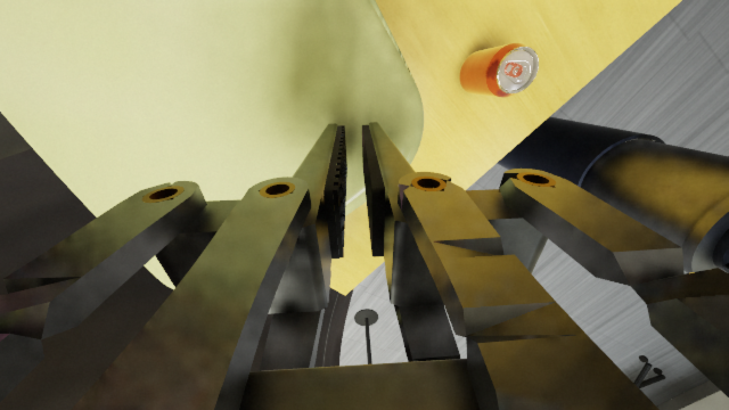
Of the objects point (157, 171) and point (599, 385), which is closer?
point (599, 385)

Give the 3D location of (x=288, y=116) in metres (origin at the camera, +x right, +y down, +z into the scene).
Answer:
(-0.037, -0.043, 0.118)

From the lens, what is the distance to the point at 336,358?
87.9cm

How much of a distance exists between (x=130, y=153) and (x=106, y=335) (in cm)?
57.3

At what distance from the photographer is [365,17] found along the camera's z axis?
104 mm

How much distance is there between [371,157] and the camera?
0.230ft

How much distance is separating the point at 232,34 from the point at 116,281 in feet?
0.407

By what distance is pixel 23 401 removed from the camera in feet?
1.161

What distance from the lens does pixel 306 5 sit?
0.105 metres

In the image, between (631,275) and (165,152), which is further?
(165,152)

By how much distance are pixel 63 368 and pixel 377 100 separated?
665mm

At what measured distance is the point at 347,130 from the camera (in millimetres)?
117

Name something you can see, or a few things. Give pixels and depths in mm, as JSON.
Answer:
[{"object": "orange pop can", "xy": [515, 73], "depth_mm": 315}]

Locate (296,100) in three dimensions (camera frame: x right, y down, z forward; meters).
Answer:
(-0.032, -0.050, 0.116)

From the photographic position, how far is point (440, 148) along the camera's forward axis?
0.469m

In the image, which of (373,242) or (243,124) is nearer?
(373,242)

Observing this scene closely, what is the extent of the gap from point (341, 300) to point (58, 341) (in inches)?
30.77

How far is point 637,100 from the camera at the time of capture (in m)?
1.187
